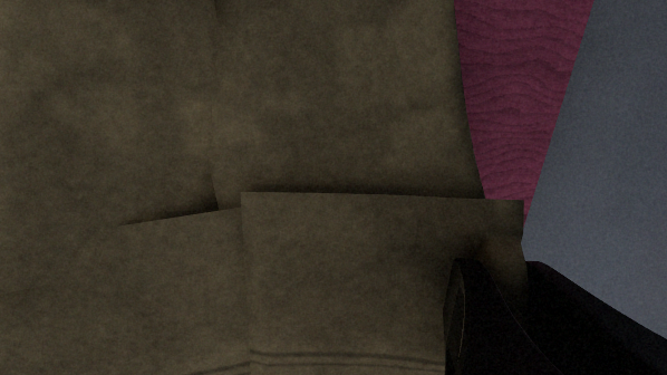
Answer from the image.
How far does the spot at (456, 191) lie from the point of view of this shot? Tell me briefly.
Roughly 0.124 metres from the viewpoint.
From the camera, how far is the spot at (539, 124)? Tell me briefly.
Somewhere near 0.211 metres.
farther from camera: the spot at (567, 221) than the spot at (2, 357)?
Yep.
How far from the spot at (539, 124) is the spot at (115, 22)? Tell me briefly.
It's about 0.188 metres.
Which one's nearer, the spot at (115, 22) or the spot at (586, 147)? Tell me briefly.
The spot at (115, 22) is closest.
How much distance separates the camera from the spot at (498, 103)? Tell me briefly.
I'd estimate 0.191 metres.
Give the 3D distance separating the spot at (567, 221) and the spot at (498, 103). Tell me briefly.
It's about 0.184 metres.
